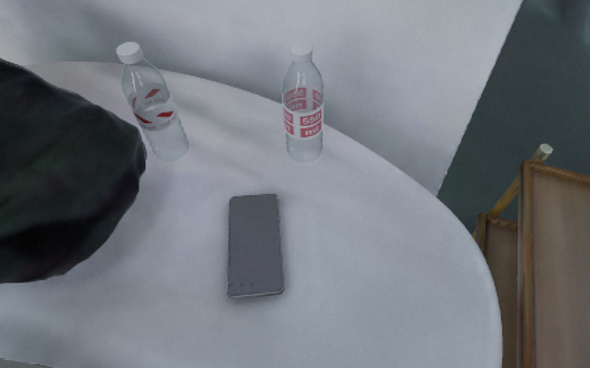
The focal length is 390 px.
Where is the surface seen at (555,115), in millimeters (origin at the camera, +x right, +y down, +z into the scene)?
(1221, -319, 1738)

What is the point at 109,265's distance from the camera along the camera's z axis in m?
0.584

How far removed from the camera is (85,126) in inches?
17.86

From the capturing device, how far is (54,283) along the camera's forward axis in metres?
0.573

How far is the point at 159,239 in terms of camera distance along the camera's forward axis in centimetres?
60.4

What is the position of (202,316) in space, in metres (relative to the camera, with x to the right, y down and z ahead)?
(-0.118, 0.171, 0.536)

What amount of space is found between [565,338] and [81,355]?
667 mm

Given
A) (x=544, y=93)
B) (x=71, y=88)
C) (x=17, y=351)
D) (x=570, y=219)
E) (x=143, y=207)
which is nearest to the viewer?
(x=17, y=351)

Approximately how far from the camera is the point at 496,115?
1.752 m

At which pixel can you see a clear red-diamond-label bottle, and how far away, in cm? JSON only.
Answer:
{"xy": [156, 102], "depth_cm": 58.0}

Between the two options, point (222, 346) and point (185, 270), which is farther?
point (185, 270)

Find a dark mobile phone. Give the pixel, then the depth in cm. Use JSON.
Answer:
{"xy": [256, 212], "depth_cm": 60.9}

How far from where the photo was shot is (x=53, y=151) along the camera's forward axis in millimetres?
433

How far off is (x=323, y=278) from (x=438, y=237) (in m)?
0.184

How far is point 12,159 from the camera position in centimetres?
43.5

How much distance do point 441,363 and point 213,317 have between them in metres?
0.294

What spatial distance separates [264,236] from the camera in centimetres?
58.6

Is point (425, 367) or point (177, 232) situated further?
point (177, 232)

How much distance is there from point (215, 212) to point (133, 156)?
0.154 m
